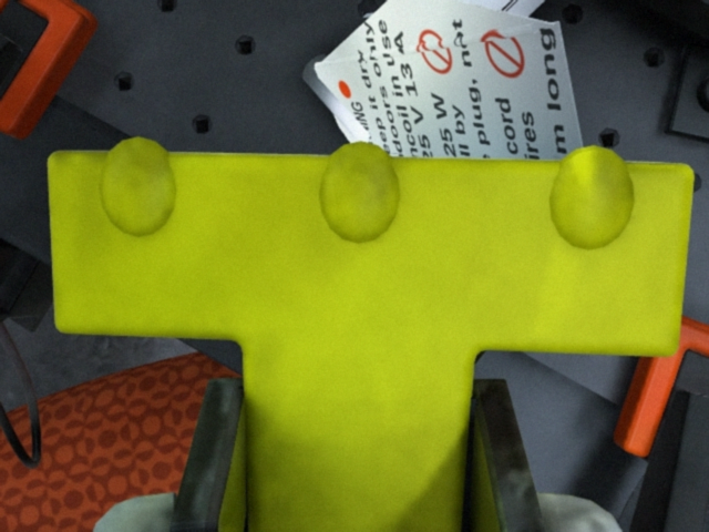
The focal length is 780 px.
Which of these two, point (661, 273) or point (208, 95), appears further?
point (208, 95)

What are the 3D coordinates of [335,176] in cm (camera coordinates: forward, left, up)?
(12.8, 0.3, 1.5)

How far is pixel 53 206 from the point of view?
13.4 centimetres

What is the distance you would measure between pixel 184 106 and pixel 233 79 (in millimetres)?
16

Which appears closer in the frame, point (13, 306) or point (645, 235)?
point (645, 235)

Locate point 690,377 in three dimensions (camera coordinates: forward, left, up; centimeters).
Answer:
(20.3, -8.7, -2.9)

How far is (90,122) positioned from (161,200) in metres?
0.117

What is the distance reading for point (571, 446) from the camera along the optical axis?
22.7 centimetres

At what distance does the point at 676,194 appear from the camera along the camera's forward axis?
125 millimetres

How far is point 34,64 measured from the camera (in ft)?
0.694

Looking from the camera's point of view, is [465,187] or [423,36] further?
[423,36]

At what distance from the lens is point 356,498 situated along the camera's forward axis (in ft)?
0.452

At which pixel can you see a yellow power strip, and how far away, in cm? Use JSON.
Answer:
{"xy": [400, 306], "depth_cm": 13.1}

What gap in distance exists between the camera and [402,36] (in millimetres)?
171

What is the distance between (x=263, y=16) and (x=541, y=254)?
0.420 feet

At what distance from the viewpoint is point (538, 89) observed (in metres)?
0.146

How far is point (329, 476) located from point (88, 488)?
0.412 meters

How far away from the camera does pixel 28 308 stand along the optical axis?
0.302m
